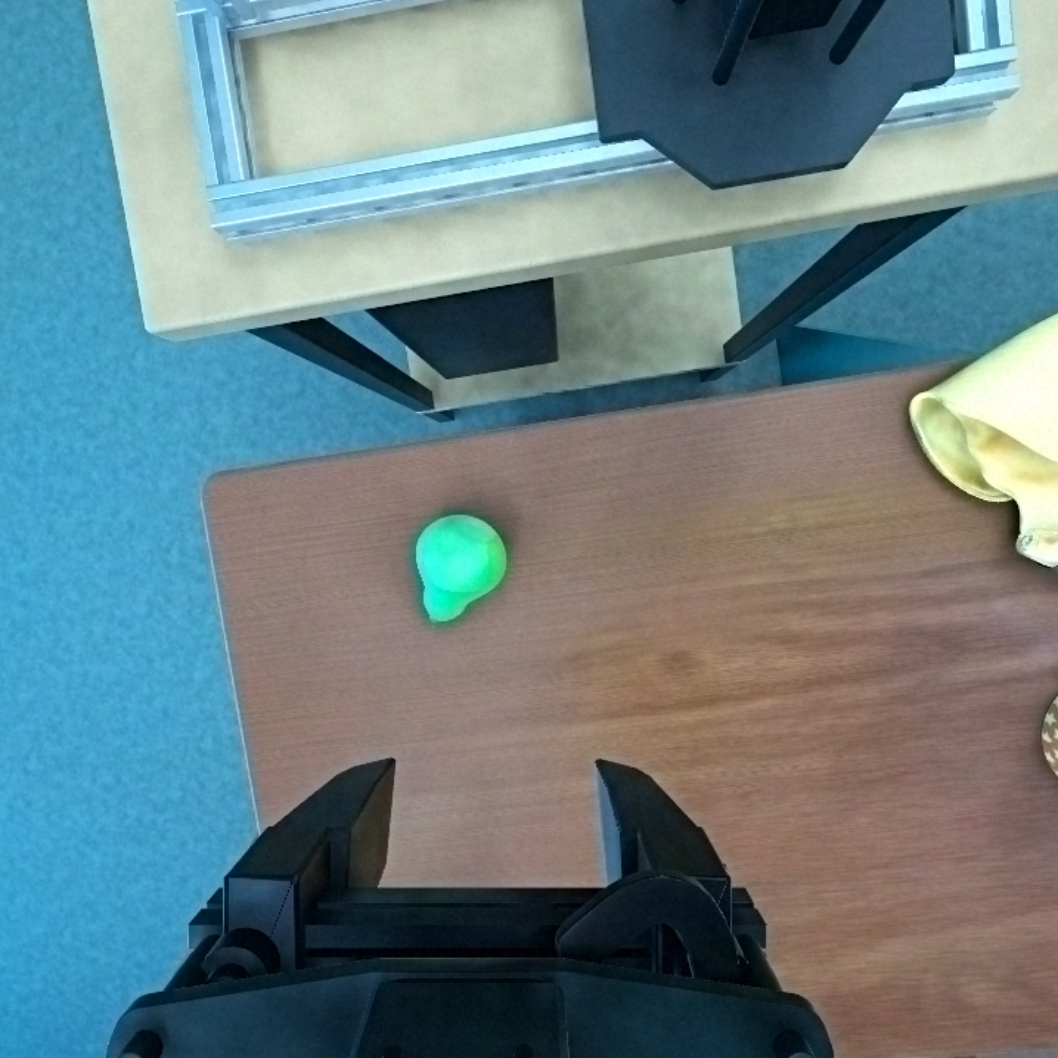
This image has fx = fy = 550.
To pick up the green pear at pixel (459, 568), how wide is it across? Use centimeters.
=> Around 3.8 cm.
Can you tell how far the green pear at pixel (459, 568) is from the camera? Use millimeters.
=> Around 236 mm.
